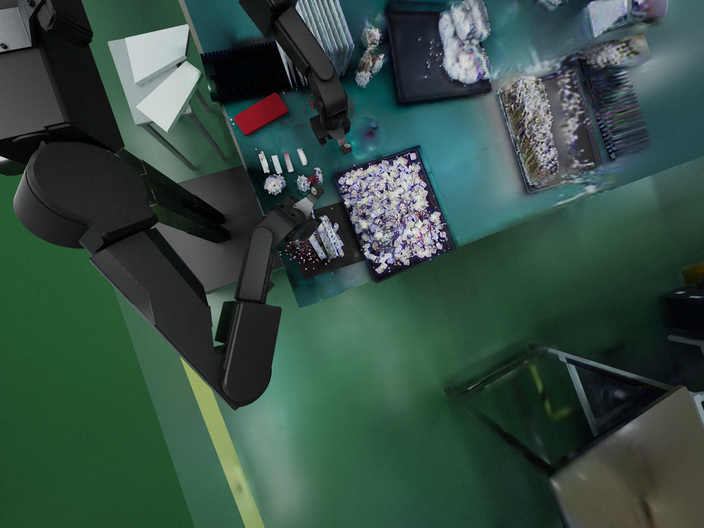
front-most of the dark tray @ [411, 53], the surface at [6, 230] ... The dark tray @ [411, 53]
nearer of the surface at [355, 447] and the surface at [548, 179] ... The surface at [548, 179]
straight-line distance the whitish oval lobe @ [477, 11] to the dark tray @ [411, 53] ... 260 millimetres
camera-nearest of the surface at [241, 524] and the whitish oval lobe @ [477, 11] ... The whitish oval lobe @ [477, 11]
